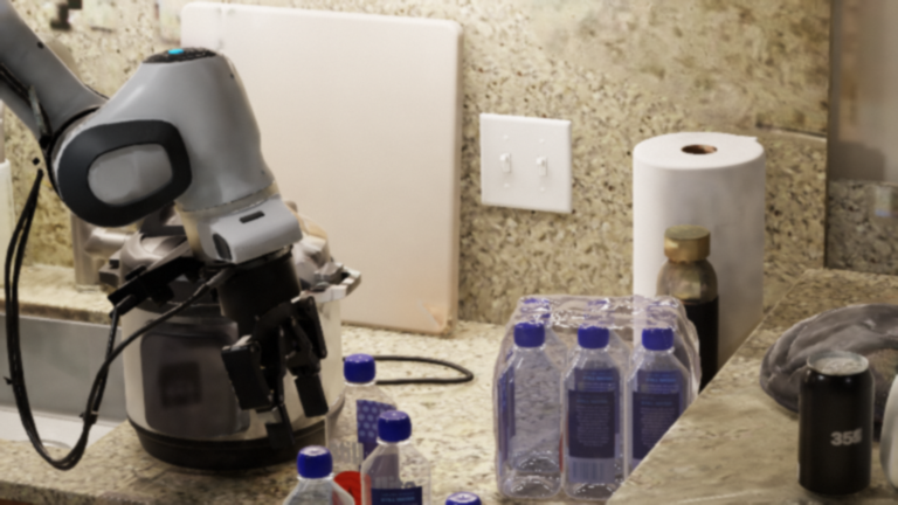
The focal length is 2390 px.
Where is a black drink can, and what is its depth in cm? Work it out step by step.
Pixel: (824, 415)
Edge pixels: (834, 498), (837, 350)
Apparent span = √((837 - 834)² + (498 - 350)²) = 148 px
True span ≈ 13.3 cm
Depth = focal length × true span / apparent span = 2390 × 13.3 / 148 = 214.8 cm
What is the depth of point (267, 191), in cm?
204.1
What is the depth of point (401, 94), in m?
2.843
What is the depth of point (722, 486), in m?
2.173
